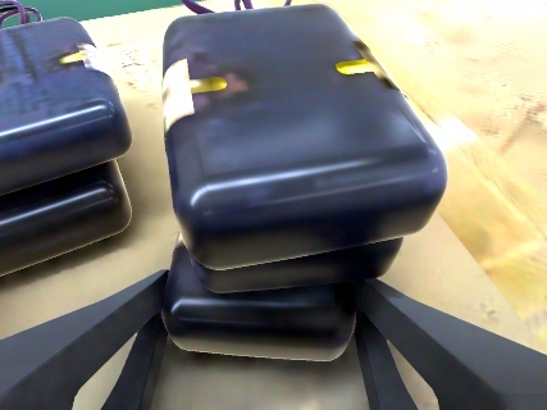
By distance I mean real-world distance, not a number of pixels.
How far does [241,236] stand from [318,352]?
5.7cm

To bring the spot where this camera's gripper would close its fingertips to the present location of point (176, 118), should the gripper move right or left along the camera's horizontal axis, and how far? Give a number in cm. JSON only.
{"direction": "left", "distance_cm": 1.7}

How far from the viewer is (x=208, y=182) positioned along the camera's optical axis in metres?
0.07

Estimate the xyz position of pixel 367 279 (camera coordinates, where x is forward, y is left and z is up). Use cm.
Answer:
(11.2, -2.7, -2.2)

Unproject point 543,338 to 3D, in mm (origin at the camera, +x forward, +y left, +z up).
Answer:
(131, -91, -45)

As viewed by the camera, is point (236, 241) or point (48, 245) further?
point (48, 245)

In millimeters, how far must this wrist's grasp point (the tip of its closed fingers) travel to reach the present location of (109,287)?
58

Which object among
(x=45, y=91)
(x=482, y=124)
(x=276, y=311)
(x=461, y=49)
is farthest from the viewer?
(x=461, y=49)

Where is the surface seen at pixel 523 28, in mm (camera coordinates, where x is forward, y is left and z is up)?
(273, -175, 123)

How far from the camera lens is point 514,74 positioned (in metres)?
0.23

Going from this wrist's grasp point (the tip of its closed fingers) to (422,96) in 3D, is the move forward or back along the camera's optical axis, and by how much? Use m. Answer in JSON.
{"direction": "forward", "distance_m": 0.090}

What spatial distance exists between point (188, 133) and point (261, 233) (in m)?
0.03

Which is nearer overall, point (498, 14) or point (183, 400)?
point (183, 400)

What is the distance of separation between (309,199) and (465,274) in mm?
103

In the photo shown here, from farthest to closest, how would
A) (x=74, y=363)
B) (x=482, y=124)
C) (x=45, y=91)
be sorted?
(x=482, y=124) > (x=45, y=91) > (x=74, y=363)

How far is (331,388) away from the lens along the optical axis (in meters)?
0.12

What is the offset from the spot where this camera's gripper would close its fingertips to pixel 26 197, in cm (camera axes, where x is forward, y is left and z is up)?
(0.6, 8.3, 3.0)

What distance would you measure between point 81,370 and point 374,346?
77mm

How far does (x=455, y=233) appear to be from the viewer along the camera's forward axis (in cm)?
15.9

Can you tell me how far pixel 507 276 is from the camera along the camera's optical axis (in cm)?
14.7

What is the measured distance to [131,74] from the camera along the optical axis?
23.1 centimetres

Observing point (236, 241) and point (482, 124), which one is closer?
point (236, 241)

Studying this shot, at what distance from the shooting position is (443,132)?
0.20 metres

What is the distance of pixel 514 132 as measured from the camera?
0.658 feet

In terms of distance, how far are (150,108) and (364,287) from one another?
0.16 metres

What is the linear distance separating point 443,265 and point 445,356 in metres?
0.09

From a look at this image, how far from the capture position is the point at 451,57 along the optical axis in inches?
9.75
